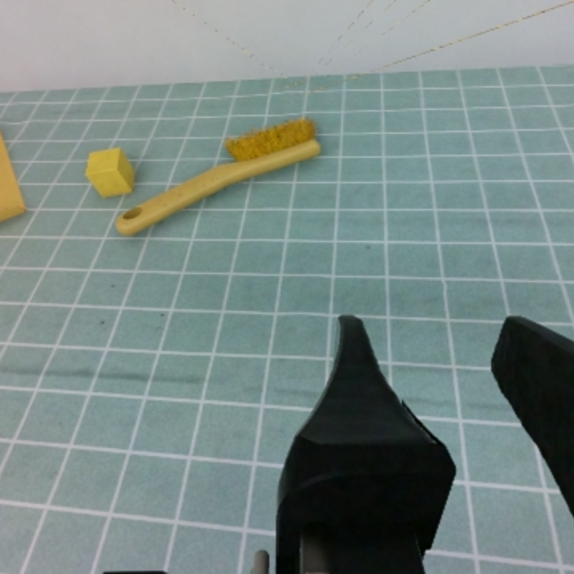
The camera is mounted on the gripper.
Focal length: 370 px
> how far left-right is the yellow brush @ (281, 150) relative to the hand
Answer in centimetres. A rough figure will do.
About 6cm left, I think.
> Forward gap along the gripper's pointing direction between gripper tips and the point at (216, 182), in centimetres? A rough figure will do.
30cm more.
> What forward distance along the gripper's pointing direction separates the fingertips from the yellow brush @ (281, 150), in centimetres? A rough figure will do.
Around 32cm forward.
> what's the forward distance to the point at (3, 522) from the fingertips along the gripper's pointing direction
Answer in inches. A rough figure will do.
Close to 2in.
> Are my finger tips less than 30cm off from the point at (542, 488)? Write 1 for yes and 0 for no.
1
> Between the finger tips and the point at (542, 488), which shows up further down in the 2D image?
In the 2D image, the point at (542, 488) appears further down.
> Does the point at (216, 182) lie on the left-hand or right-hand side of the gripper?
The answer is left.
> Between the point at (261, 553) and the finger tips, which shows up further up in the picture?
In the picture, the finger tips appear further up.
